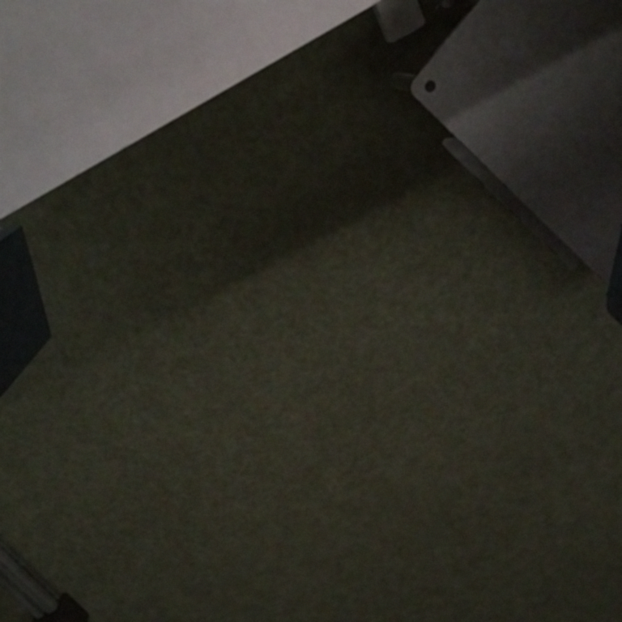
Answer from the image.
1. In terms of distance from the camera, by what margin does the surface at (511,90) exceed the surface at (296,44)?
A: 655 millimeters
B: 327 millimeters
B
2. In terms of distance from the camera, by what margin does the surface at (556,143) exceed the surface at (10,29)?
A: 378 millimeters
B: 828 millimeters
A
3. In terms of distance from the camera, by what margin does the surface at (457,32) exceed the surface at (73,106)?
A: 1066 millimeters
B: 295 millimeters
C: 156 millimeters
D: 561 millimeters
B
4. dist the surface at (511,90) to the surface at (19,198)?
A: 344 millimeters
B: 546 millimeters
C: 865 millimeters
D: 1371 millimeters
B
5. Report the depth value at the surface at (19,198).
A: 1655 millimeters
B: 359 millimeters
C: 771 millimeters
B
